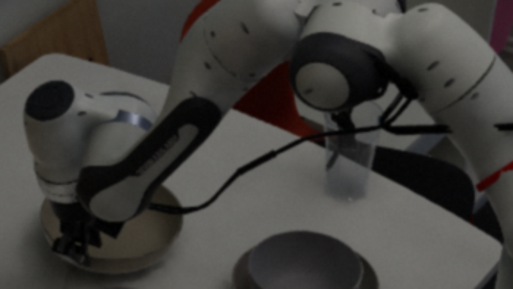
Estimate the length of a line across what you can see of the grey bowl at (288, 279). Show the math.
Real span: about 17.0 cm
Edges: (249, 279), (362, 279)
Span in pixels = 362 - 249 = 113 px
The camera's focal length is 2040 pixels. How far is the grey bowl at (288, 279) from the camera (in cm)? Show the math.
Depth = focal length * real span / span in pixels = 2040 * 17.0 / 113 = 306.9 cm
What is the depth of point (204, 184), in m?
3.25
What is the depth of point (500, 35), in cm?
426.4
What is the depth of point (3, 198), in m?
3.20
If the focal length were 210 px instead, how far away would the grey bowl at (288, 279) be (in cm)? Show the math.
Depth = focal length * real span / span in pixels = 210 * 17.0 / 113 = 31.6 cm
